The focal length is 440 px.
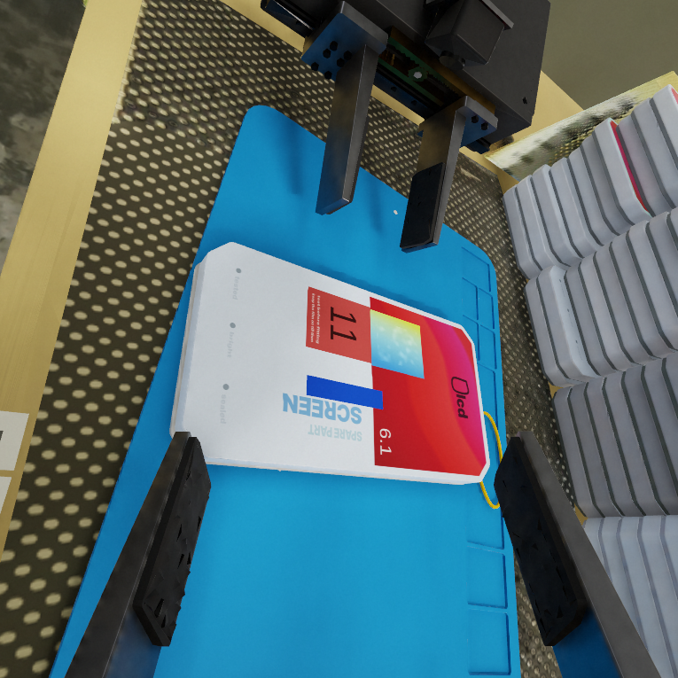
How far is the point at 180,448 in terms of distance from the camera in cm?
11.8

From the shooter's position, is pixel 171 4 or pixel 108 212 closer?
pixel 108 212

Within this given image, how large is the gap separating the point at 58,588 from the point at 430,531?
154mm

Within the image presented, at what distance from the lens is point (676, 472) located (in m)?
0.245

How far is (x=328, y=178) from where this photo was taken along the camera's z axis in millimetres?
212

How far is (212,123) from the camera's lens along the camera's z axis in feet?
0.743

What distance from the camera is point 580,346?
1.067ft

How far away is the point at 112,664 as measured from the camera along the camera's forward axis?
8.0 cm

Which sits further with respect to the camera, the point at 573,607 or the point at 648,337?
the point at 648,337

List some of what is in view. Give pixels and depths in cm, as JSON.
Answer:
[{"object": "white box", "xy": [338, 373], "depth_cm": 19.8}]

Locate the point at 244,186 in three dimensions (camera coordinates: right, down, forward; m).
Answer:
(-0.047, -0.076, 0.219)

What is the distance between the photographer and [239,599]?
0.155 metres

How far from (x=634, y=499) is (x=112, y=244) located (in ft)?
1.032

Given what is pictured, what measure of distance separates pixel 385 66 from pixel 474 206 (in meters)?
0.162

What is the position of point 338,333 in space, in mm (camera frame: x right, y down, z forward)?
(0, -2, 206)

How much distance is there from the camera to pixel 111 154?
0.616 ft

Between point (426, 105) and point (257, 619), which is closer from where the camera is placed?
point (257, 619)

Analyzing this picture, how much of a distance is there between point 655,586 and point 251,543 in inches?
9.08
